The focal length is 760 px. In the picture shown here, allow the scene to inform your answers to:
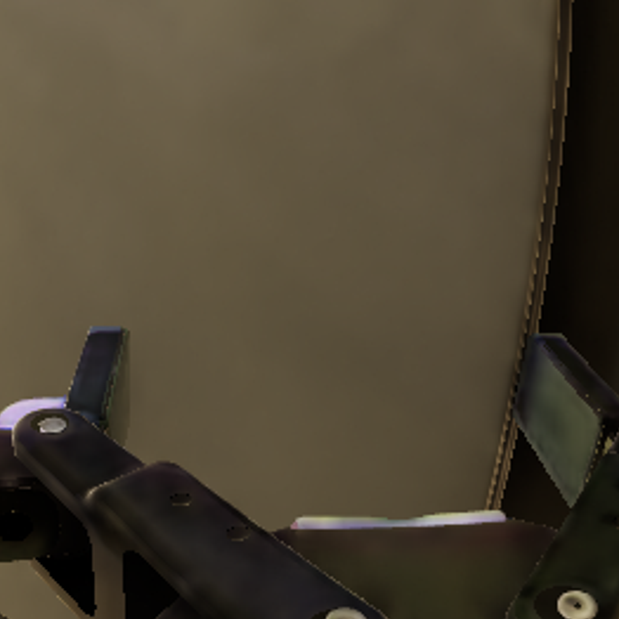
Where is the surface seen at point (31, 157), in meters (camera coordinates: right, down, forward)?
(-0.079, -0.043, 0.204)

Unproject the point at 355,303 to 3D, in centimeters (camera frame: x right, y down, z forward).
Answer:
(1.0, -0.1, 17.2)

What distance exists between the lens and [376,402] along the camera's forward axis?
0.18m

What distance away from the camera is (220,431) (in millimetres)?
202

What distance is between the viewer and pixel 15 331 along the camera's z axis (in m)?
0.23

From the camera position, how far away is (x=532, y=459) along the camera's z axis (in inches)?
7.82

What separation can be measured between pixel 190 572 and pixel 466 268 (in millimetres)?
99

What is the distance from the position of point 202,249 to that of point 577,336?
9.6cm

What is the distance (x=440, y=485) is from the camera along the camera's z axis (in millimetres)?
177

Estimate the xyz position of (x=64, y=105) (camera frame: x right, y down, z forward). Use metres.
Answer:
(-0.065, -0.055, 0.193)

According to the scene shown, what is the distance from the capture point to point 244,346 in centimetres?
19.0

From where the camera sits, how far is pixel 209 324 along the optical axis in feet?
0.63

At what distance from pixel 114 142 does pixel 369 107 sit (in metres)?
0.07

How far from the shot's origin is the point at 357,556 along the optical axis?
93 mm

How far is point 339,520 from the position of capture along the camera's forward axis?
10.1 centimetres
